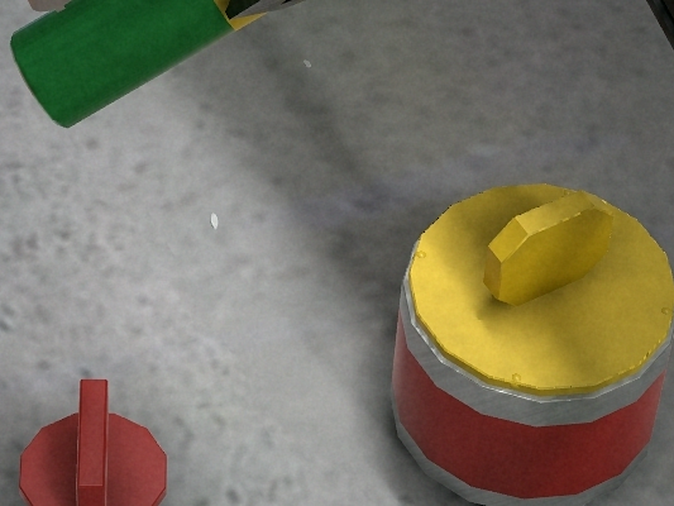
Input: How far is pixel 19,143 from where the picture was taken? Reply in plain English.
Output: Pixel 19,143 is at a depth of 58.8 cm.
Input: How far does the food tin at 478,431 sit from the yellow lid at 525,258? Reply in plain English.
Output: The 3D distance between the yellow lid at 525,258 and the food tin at 478,431 comes to 3.4 cm.
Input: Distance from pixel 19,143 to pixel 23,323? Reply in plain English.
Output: The 3D distance between pixel 23,323 and pixel 19,143 comes to 4.7 cm.
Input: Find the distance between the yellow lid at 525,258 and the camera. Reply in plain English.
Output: The distance from the camera to the yellow lid at 525,258 is 50.8 cm.
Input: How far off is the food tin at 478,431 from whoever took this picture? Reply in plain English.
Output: The distance between the lens and the food tin at 478,431 is 51.8 cm.
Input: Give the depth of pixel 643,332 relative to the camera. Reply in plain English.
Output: Measured from the camera, pixel 643,332 is 51.5 cm away.
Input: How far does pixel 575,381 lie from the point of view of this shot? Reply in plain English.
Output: Pixel 575,381 lies at roughly 50.7 cm from the camera.
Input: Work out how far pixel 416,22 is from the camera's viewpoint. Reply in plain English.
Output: Along the camera's viewing axis, pixel 416,22 is 61.6 cm out.
